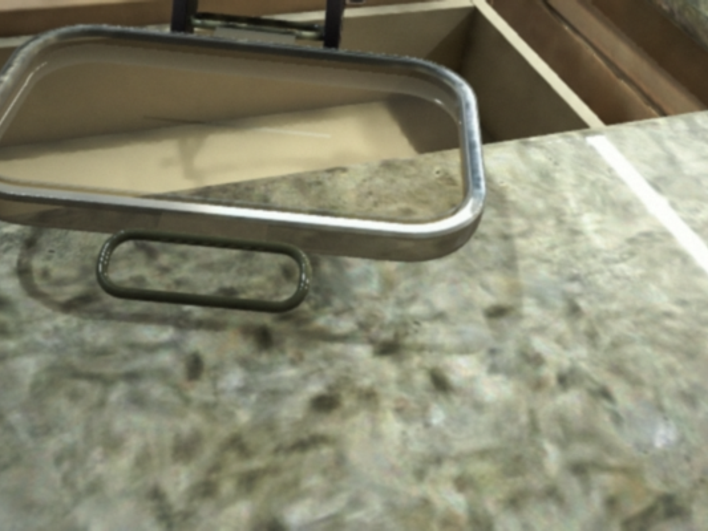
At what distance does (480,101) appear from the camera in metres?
0.652

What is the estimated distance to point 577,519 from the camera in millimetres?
257

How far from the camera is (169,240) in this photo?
26.6 cm

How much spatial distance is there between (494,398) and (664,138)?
0.654ft

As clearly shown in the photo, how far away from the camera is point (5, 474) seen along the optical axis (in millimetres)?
250

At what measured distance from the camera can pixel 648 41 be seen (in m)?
0.646

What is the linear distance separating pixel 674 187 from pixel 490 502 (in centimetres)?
19.9

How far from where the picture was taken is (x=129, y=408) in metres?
0.271

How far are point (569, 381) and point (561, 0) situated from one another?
21.15 inches

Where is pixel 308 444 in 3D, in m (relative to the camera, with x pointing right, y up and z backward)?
(-0.015, -0.057, -0.268)

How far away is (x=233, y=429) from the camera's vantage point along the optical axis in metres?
0.269

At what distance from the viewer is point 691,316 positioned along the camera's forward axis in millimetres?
326

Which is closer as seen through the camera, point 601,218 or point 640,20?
point 601,218

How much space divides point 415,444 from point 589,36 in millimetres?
543

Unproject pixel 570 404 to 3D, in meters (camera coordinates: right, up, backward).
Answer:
(0.075, -0.048, -0.289)

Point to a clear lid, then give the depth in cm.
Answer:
(157, 179), 29.3 cm

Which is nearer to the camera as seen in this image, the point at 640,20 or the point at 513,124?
the point at 513,124

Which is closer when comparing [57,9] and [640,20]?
[57,9]
